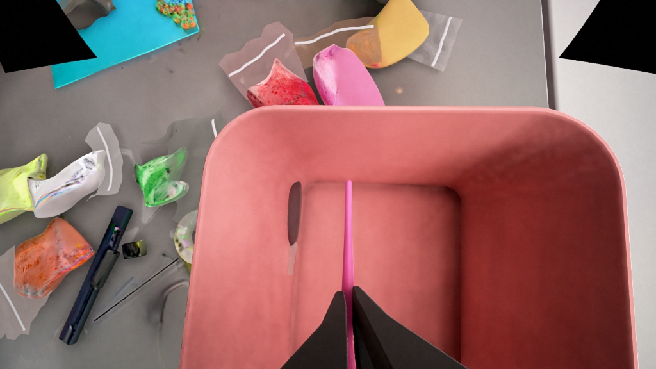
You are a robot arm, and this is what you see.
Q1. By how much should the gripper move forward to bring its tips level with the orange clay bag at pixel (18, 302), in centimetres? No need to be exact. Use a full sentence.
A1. Moving straight along its axis, the tool tip reaches the level of the orange clay bag at pixel (18, 302) after 9 centimetres.

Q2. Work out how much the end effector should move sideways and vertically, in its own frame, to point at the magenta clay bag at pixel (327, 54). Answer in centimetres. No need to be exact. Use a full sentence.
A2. The alignment correction needed for the magenta clay bag at pixel (327, 54) in the gripper's frame is 1 centimetre to the left and 12 centimetres up.

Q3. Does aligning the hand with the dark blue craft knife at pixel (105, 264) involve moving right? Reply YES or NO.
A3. NO.

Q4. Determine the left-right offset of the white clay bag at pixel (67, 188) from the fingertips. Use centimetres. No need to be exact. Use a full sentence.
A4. The left/right gap between the gripper fingers and the white clay bag at pixel (67, 188) measures 21 centimetres to the left.

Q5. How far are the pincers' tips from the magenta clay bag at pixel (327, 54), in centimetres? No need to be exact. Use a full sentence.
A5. Measured from the fingertips, the magenta clay bag at pixel (327, 54) is 17 centimetres away.

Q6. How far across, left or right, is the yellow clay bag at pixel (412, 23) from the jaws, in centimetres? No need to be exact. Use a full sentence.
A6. Compared with the fingertips, the yellow clay bag at pixel (412, 23) sits off to the side by 6 centimetres to the right.

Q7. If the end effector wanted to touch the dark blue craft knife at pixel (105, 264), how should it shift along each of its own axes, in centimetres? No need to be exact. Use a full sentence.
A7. In the gripper frame, the offset from the fingertips to the dark blue craft knife at pixel (105, 264) is 18 centimetres to the left, 4 centimetres down and 9 centimetres forward.

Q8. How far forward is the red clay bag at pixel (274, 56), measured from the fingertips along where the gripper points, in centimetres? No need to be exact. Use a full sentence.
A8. Along the tool axis, the red clay bag at pixel (274, 56) sits beyond the tool tip by 14 centimetres.

